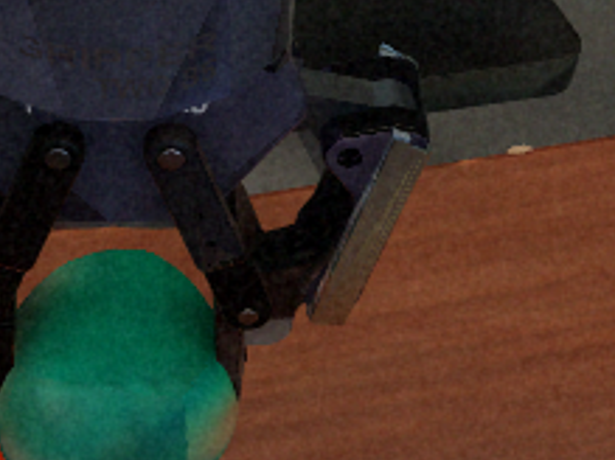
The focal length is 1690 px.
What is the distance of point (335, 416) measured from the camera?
1.810 ft

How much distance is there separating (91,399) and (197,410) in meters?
0.027

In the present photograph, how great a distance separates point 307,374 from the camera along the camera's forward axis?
1.847 ft

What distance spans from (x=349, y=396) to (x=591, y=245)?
0.391ft

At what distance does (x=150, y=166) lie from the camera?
0.364m

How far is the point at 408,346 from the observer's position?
577mm

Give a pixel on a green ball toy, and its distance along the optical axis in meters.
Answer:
[139, 436], 0.410 meters

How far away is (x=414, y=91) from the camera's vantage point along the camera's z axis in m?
0.385

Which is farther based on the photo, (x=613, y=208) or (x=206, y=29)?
(x=613, y=208)

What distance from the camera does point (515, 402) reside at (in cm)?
56.5

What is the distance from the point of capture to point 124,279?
1.387 ft

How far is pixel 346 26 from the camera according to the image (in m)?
0.777

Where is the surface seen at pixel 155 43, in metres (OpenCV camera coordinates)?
(-0.028, -0.035, 0.316)

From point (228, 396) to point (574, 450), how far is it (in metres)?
0.169

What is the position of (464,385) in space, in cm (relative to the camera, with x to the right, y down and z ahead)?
(5.2, 5.1, 56.7)

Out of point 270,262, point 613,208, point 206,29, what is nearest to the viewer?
point 206,29

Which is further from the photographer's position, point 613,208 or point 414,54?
point 414,54

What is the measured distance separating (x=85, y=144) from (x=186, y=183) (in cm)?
2.4
